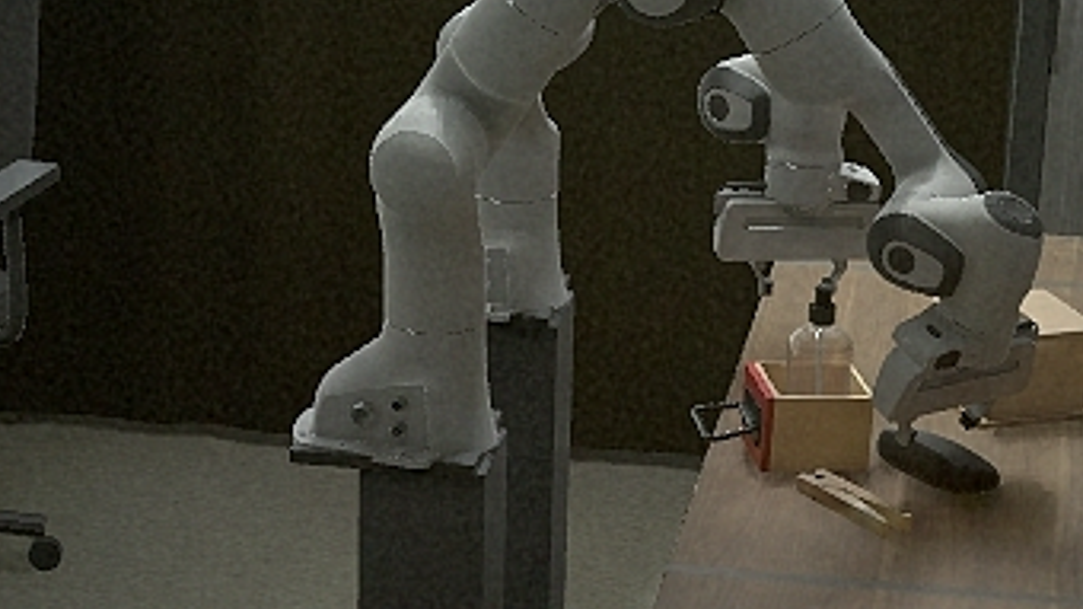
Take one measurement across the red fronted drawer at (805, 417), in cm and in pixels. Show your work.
Real span ≈ 20.2 cm
Opposite edges: (692, 417), (871, 417)
Apparent span = 871 - 692 = 179 px
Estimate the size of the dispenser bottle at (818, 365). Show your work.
Real span ≈ 7.6 cm
Opposite edges: (817, 394), (821, 325)
Apparent span = √((821 - 817)² + (394 - 325)²) = 69 px
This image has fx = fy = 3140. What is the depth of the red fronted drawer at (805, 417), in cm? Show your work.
Distance from the camera = focal length × real span / apparent span = 3140 × 20.2 / 179 = 354.3 cm
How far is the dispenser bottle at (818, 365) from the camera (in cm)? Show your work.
Distance from the camera = focal length × real span / apparent span = 3140 × 7.6 / 69 = 345.9 cm
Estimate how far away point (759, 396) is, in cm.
344.7
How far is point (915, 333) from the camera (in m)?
3.32
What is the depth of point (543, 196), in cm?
385.4
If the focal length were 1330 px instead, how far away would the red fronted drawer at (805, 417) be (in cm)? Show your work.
Distance from the camera = focal length × real span / apparent span = 1330 × 20.2 / 179 = 150.1 cm
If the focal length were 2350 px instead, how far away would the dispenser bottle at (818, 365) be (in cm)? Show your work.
Distance from the camera = focal length × real span / apparent span = 2350 × 7.6 / 69 = 258.8 cm
